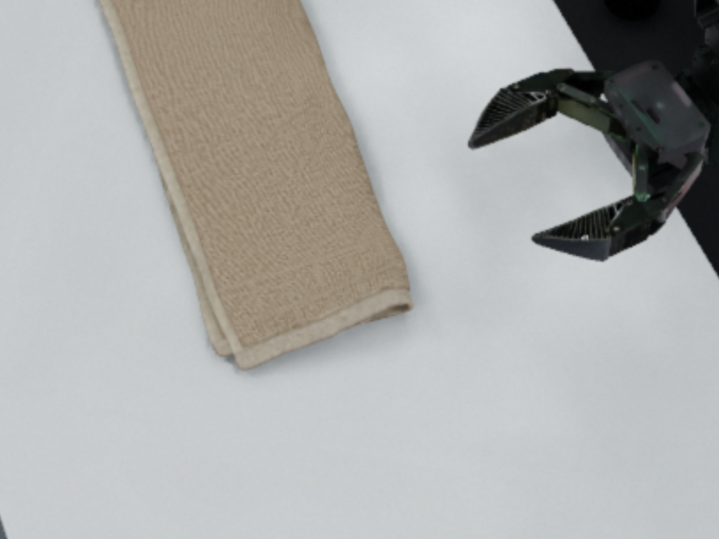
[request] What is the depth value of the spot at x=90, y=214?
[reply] I'd estimate 134 centimetres.
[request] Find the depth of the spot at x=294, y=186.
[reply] Approximately 135 centimetres.
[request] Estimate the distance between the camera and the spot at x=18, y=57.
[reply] Close to 142 centimetres.
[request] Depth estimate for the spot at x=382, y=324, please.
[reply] About 131 centimetres from the camera.
